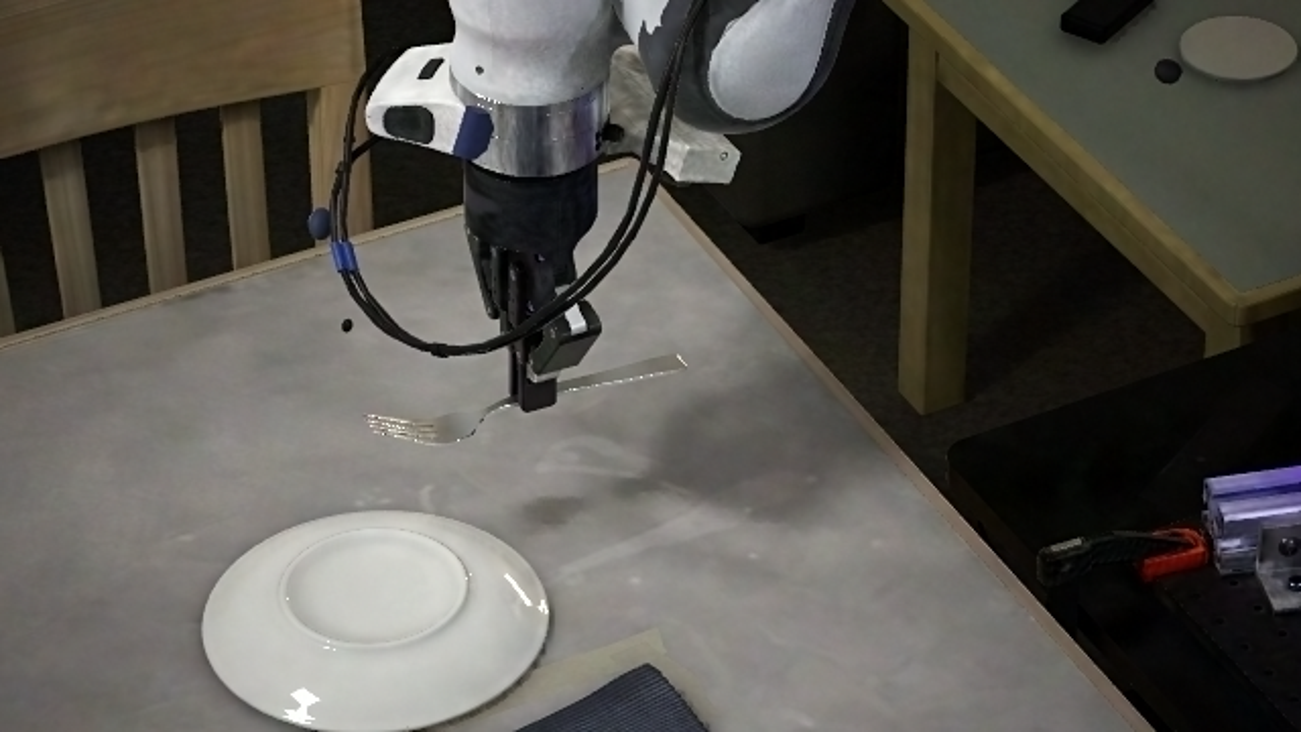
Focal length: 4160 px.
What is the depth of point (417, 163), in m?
4.115
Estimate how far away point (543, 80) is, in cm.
222.6
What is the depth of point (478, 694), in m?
2.310
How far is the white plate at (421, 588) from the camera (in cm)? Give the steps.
Physical span ~ 19.6 cm
Edges: (203, 621), (548, 621)
Span in the image = 548 - 203 = 345 px
Depth = focal length * physical span / span in the image = 4160 * 19.6 / 345 = 236.3 cm
